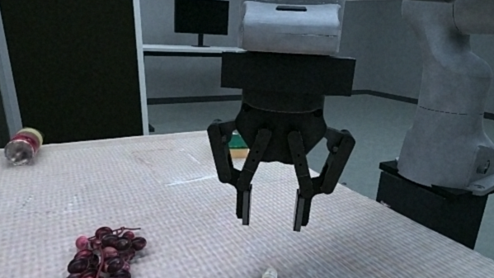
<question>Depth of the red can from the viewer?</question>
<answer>672 mm</answer>
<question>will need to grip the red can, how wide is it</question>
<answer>57 mm</answer>
